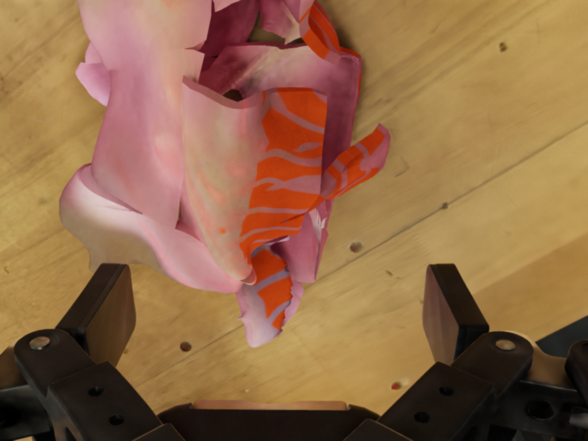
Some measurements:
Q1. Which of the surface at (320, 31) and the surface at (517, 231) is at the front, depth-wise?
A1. the surface at (320, 31)

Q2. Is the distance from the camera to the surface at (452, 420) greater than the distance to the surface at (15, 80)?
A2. no

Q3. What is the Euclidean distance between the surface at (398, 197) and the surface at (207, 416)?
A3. roughly 13.3 inches

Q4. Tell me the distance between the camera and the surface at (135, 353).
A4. roughly 19.1 inches

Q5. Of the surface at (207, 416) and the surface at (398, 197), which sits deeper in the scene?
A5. the surface at (398, 197)

